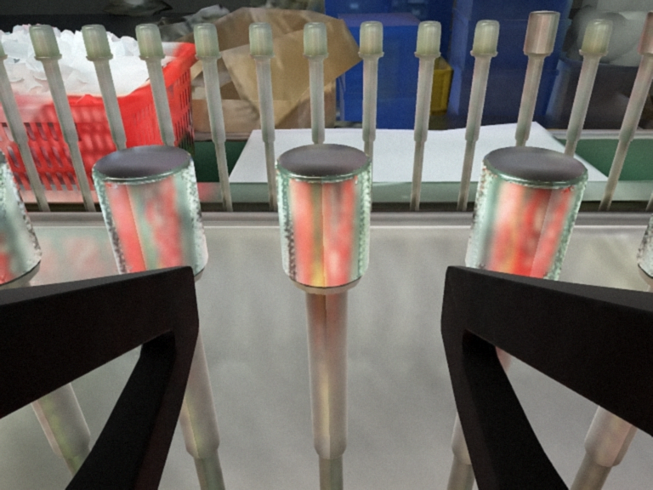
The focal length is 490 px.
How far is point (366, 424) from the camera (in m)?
0.306
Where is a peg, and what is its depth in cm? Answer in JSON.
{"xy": [94, 48], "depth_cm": 44.5}
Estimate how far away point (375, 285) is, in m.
0.433
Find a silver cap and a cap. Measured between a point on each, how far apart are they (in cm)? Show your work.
Silver cap: pixel (309, 186), depth ≈ 11.9 cm
Cap: pixel (525, 211), depth ≈ 11.8 cm
Offset across the image ≈ 5.3 cm
Depth offset = 11.9 − 11.8 = 0.1 cm
Total distance = √(offset across the image² + depth offset²) = √(5.3² + 0.1²) = 5.3 cm
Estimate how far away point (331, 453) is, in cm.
18.1
